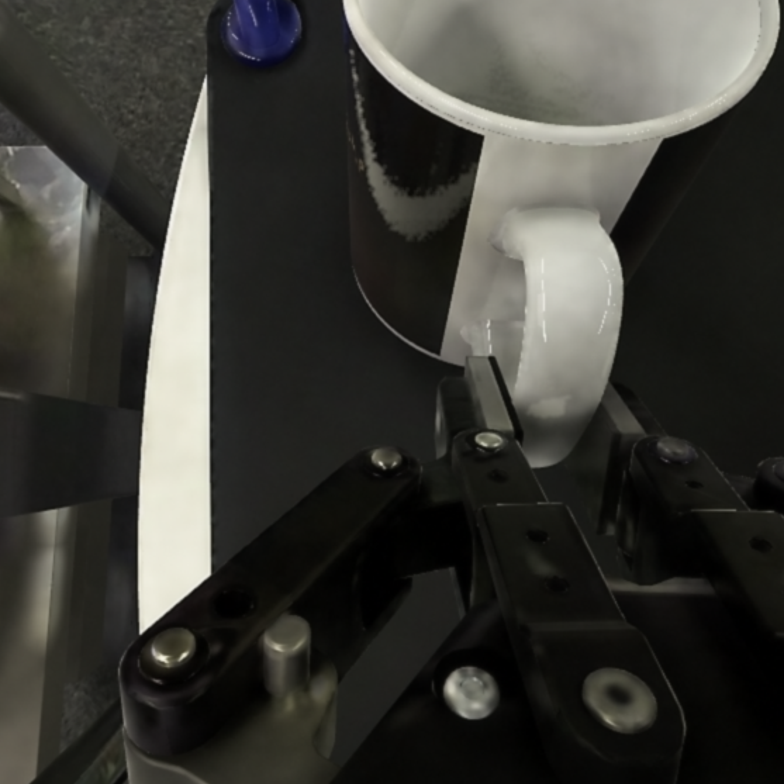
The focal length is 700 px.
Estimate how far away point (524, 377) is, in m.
0.132
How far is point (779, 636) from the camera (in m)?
0.075
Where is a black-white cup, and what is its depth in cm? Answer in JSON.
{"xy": [479, 16], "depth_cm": 19.8}
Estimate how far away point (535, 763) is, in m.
0.068
